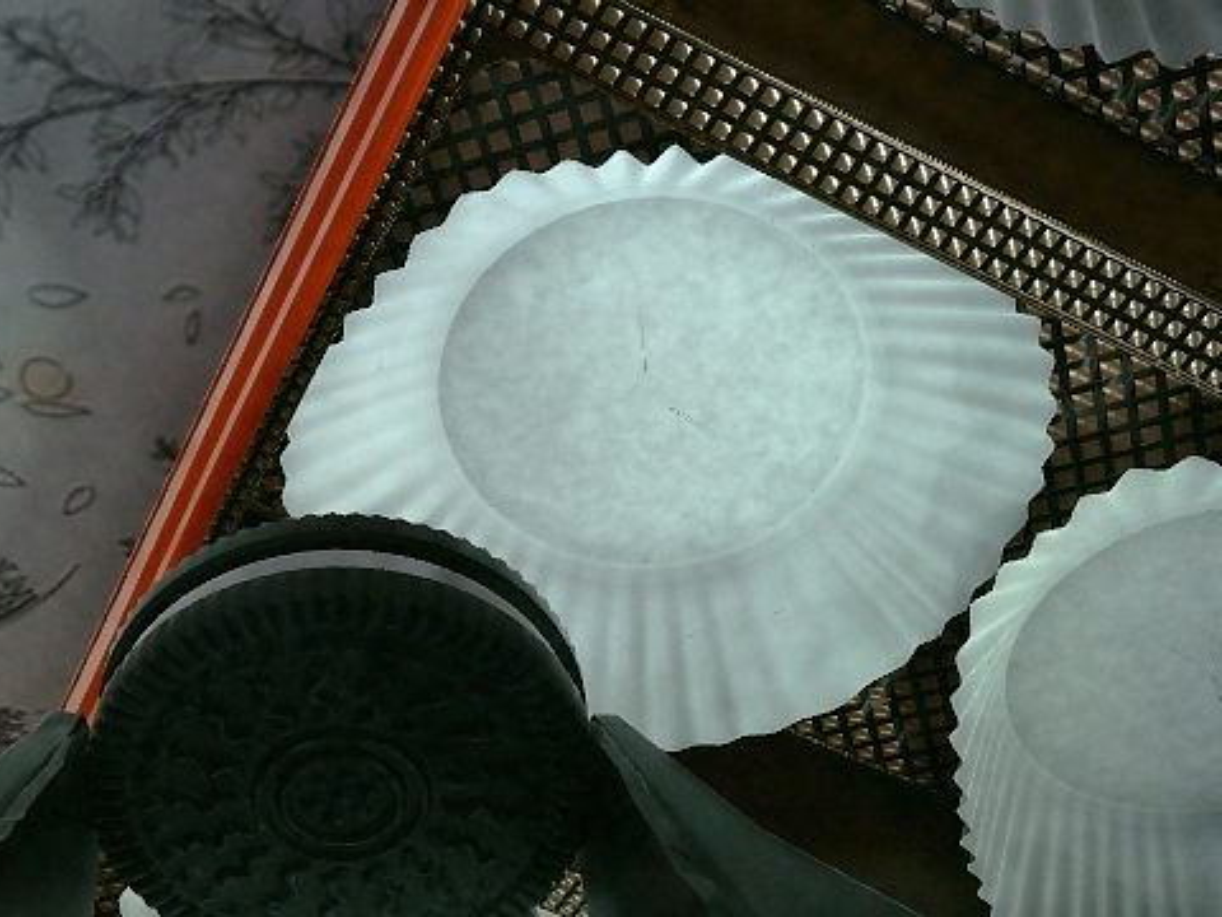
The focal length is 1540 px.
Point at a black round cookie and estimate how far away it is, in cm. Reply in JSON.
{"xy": [339, 790], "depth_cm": 13.9}
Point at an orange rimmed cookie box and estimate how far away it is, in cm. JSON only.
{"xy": [352, 146], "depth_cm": 15.0}
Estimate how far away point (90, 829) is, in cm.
14.1
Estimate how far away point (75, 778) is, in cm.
13.4
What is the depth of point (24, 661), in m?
0.257
